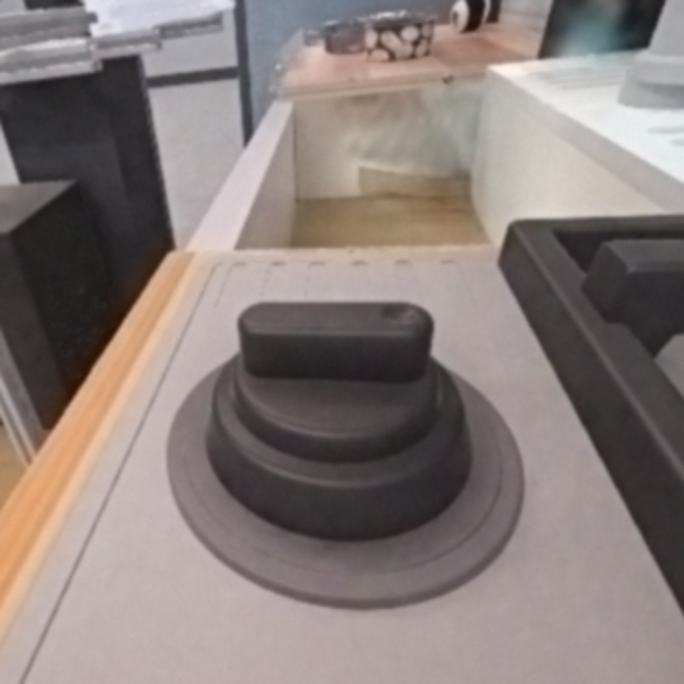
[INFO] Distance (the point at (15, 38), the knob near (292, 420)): 37.3 cm
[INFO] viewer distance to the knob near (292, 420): 5.8 cm
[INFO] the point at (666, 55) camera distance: 26.4 cm
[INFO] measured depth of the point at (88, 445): 8.5 cm
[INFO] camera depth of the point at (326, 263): 12.2 cm
